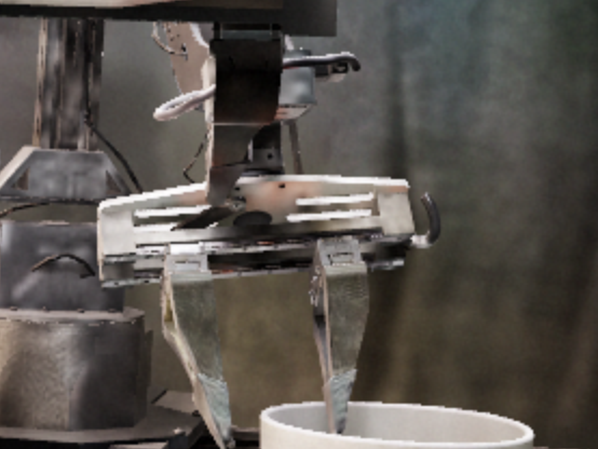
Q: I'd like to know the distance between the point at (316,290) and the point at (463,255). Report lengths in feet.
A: 1.7ft.
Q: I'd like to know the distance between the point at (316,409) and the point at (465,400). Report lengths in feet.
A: 1.7ft.
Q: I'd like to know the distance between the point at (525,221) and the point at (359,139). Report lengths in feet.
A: 0.5ft.
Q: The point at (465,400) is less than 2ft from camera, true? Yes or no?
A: No.
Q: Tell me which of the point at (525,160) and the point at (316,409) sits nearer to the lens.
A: The point at (316,409).
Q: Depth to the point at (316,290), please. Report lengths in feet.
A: 2.9ft.
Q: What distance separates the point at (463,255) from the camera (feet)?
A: 4.6ft.
